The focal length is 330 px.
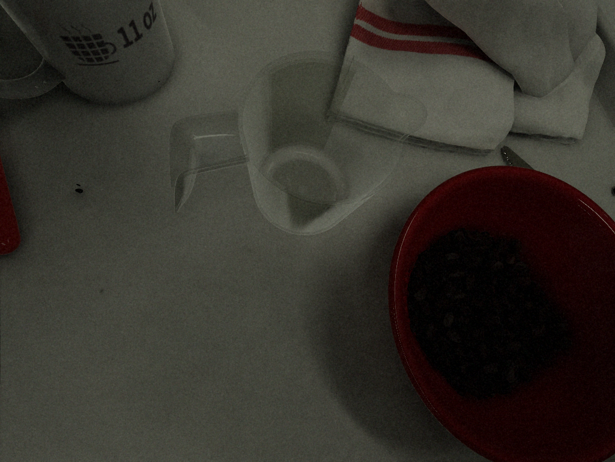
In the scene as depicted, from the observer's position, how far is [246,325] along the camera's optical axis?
0.679 feet

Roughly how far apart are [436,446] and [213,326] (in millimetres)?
157

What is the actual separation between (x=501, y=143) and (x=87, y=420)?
1.137ft

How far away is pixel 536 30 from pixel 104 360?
0.361 metres

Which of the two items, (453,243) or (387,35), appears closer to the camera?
(453,243)

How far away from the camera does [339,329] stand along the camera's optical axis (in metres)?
0.215

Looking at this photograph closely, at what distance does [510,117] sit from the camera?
259mm

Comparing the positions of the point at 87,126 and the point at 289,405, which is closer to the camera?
the point at 289,405

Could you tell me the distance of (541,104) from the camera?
28.2 cm

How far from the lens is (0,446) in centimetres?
17.3

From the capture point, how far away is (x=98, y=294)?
19.9 cm

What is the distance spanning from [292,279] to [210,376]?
0.076m

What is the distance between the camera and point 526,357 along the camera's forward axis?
8.54 inches

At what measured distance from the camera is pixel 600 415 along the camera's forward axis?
179 millimetres

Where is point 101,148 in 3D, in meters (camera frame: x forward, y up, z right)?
(0.222, 0.055, -0.139)

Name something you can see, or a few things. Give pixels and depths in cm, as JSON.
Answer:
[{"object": "clear measuring jug", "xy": [314, 109], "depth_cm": 20.2}]

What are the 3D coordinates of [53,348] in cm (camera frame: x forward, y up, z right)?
(18.8, -6.7, -14.5)

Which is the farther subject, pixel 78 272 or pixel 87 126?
pixel 87 126
